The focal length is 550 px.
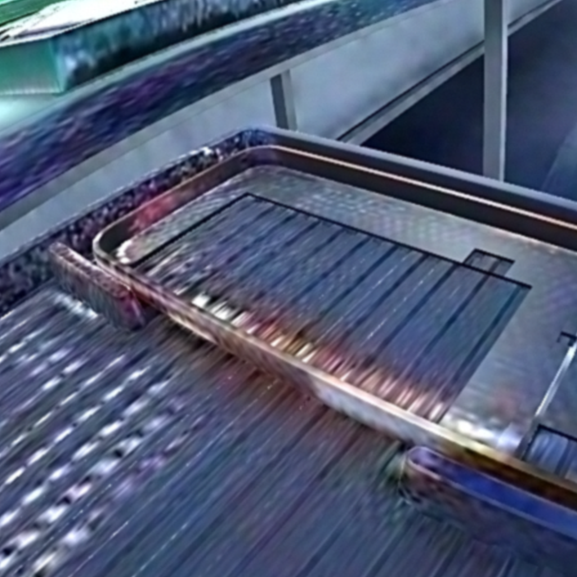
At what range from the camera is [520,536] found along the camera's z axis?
0.075 metres

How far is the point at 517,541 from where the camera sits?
76 millimetres

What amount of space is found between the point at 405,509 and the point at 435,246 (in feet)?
0.258

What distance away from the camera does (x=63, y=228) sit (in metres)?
0.163

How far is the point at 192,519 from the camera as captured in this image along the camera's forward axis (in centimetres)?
9.3

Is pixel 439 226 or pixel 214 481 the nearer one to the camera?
pixel 214 481

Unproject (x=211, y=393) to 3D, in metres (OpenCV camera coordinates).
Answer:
(-0.017, 0.023, 0.118)

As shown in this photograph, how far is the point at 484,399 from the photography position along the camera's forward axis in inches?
4.04

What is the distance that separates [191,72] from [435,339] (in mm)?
208

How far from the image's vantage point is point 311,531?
8.8cm

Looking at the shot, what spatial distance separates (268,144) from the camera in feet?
0.668

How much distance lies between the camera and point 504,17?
0.946 m

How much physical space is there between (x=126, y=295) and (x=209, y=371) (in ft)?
0.096

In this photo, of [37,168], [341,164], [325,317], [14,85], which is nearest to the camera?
[325,317]

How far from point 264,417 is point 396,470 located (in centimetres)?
2.9

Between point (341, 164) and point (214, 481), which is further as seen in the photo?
point (341, 164)

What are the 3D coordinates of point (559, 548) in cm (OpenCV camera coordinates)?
(3.9, 4.1, 7.1)

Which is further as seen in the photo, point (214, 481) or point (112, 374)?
point (112, 374)

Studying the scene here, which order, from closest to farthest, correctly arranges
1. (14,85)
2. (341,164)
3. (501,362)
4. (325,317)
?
(501,362), (325,317), (341,164), (14,85)

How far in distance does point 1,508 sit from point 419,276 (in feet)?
0.372

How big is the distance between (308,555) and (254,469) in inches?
0.82

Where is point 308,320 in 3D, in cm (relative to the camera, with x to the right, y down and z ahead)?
(0.5, 0.7, 13.2)

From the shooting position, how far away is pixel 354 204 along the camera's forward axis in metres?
0.170
